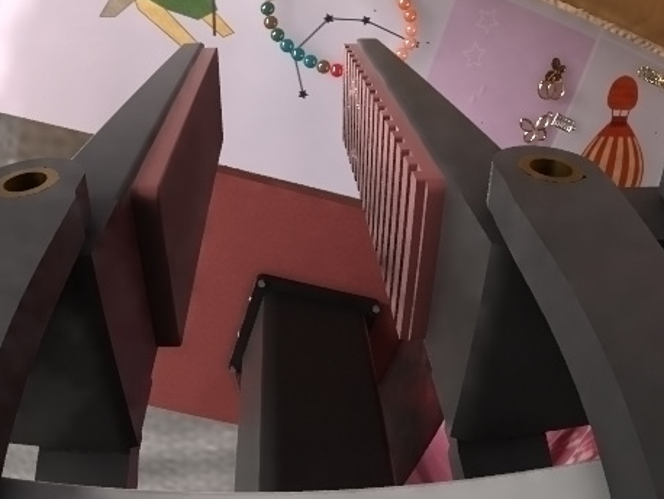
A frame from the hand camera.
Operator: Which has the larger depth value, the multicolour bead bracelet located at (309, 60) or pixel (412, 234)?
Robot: My answer is the multicolour bead bracelet located at (309, 60).
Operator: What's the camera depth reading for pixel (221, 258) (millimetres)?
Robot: It's 834 mm away.
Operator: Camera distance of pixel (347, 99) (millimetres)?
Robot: Roughly 117 mm from the viewpoint.
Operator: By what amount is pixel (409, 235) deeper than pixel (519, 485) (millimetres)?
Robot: Pixel (409, 235) is farther by 37 mm.
